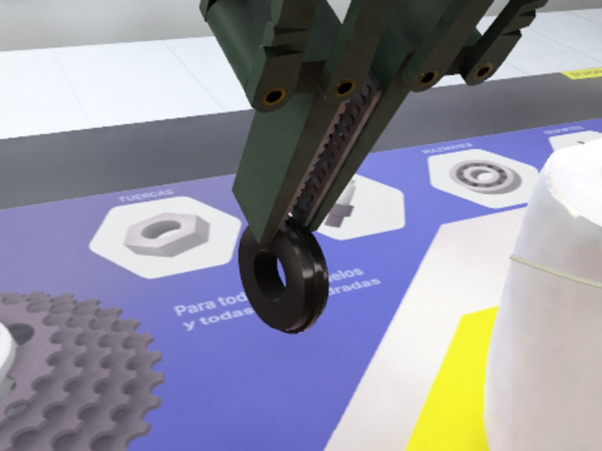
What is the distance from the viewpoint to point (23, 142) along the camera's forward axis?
0.48 m

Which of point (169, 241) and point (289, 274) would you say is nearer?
point (289, 274)

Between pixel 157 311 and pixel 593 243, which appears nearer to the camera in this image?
pixel 593 243

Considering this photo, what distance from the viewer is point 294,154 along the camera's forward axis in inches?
8.20

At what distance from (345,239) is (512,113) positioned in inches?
9.49

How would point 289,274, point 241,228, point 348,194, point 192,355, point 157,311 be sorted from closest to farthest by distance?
1. point 289,274
2. point 192,355
3. point 157,311
4. point 241,228
5. point 348,194

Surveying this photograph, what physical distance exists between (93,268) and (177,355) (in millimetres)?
76

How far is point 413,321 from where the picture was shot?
1.129 feet

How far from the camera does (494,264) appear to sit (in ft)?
1.27

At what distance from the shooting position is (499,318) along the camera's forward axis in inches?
10.00

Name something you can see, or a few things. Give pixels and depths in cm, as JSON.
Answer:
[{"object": "black ring", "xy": [297, 259], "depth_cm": 23.8}]

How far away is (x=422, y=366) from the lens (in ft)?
1.04

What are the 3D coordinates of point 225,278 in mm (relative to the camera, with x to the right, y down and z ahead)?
(-37, 26, 363)

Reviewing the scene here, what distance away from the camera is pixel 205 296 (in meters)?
0.35

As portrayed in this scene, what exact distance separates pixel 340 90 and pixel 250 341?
0.545 feet

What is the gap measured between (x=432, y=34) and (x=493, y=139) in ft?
1.16

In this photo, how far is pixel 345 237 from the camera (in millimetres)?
402

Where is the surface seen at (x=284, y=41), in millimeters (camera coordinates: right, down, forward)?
(-4, -39, 159)
